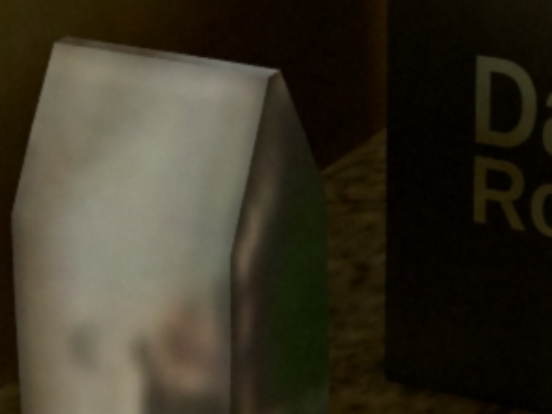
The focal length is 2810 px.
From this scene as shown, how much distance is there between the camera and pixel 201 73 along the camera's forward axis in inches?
29.02

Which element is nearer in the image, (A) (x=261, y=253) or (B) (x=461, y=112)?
(A) (x=261, y=253)

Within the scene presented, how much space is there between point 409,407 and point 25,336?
0.16 meters

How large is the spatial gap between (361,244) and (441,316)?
0.13 metres

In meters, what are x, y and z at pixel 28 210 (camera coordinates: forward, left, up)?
(0.752, 0.066, -0.001)

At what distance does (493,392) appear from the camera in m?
0.87

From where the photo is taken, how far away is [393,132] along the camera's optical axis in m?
0.86

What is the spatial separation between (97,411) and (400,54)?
160mm

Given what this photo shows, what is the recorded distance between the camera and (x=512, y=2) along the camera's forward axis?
825 millimetres

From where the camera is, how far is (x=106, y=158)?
0.74 m

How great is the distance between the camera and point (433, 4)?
0.84 metres

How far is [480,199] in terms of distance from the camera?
85.3 centimetres

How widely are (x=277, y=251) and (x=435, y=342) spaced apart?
14.3 cm

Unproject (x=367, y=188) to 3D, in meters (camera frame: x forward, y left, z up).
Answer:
(1.050, -0.034, 0.007)

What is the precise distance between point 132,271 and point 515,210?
0.508 feet

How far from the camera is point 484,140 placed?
0.84m

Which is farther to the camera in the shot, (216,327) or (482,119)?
(482,119)

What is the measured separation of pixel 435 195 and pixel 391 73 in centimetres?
4.0

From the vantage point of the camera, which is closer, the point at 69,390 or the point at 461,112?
the point at 69,390

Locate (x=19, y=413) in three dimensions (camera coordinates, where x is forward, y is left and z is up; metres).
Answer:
(0.874, 0.080, -0.064)

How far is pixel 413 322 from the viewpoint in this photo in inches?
34.62
